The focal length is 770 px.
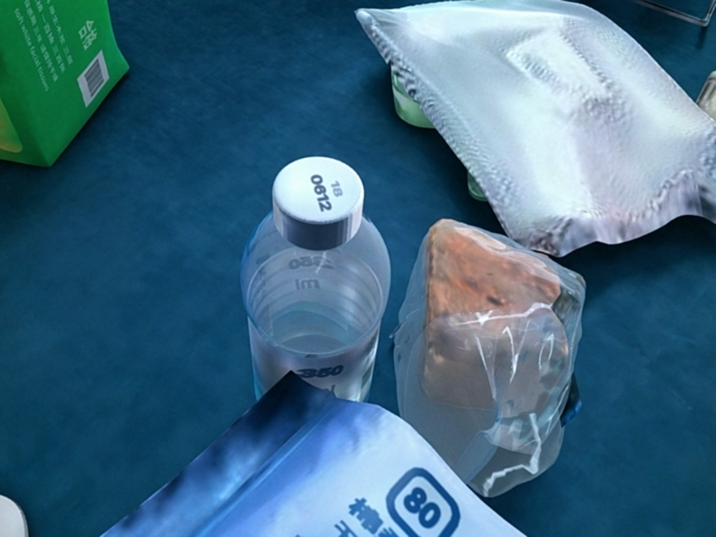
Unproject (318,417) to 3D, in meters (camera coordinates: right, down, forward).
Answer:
(-0.016, 0.060, 0.310)

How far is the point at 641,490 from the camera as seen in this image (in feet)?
1.23

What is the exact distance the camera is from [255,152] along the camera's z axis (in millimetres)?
492

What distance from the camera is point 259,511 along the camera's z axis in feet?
0.88

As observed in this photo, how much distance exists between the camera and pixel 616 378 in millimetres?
411

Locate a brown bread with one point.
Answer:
(518, 348)

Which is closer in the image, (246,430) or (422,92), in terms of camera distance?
(246,430)

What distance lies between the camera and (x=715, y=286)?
17.80 inches

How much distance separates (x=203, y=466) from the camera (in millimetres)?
285

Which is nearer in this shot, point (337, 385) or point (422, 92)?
point (337, 385)

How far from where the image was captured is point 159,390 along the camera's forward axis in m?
0.39

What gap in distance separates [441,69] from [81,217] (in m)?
0.23

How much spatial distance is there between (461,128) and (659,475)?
218 millimetres

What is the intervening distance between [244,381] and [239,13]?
30.7 centimetres

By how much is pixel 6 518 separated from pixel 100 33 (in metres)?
0.29

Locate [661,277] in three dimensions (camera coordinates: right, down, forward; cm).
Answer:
(17.8, 0.5, 45.3)

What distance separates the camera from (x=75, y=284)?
0.43 meters

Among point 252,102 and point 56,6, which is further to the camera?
point 252,102
